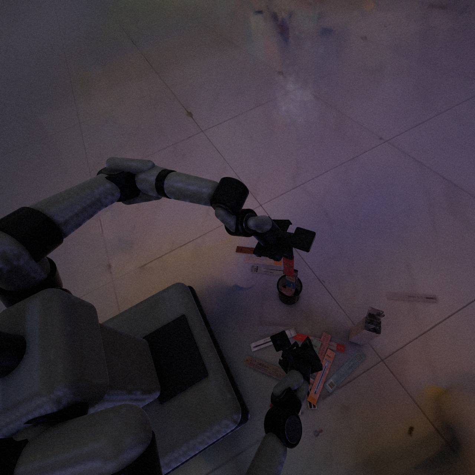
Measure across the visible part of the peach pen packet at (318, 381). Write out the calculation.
True size ≈ 17.4 cm
Endpoints: (311, 402), (331, 350)
Apparent size = √((331 − 311)² + (402 − 350)²) = 56 px
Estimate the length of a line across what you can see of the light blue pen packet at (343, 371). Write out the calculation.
True size ≈ 17.1 cm
Endpoints: (326, 389), (362, 353)
Apparent size = √((362 − 326)² + (389 − 353)²) = 51 px
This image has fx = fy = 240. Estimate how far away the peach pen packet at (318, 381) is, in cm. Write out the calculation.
Depth = focal length × true size ÷ apparent size = 240 × 17.4 ÷ 56 = 74.6 cm
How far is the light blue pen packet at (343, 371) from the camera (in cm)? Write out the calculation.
Depth = focal length × true size ÷ apparent size = 240 × 17.1 ÷ 51 = 80.5 cm
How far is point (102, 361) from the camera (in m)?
0.431
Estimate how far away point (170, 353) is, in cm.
72.5
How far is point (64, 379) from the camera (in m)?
0.339
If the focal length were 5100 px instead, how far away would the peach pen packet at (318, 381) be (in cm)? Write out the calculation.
Depth = focal length × true size ÷ apparent size = 5100 × 17.4 ÷ 56 = 1584.6 cm
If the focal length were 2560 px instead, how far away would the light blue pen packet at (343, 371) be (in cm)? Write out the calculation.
Depth = focal length × true size ÷ apparent size = 2560 × 17.1 ÷ 51 = 858.4 cm
